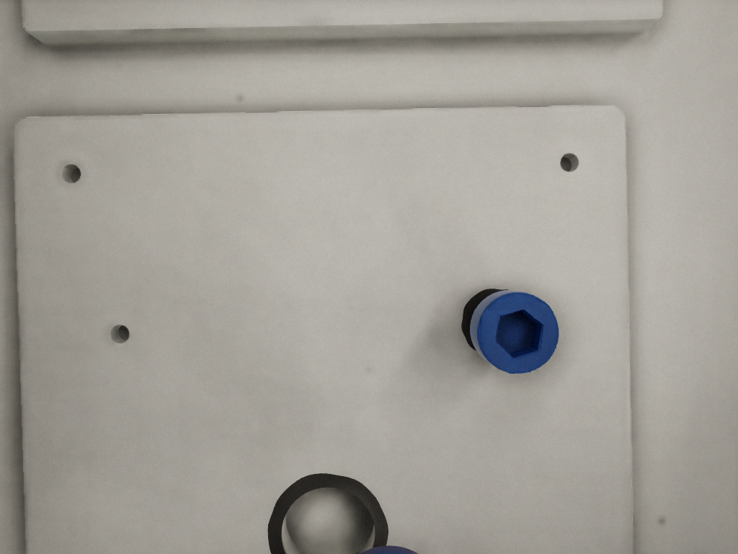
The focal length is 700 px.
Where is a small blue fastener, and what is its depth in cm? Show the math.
Position in the image: (514, 316)
Edge pixels: (480, 302), (549, 359)
Size in pixels = sqrt((549 - 480)^2 + (359 - 302)^2) = 89 px
Physical size: about 1.4 cm
Depth = focal length * physical size / size in pixels = 700 * 1.4 / 89 = 11.0 cm
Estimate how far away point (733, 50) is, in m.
0.14
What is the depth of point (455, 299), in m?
0.13
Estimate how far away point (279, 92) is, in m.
0.14
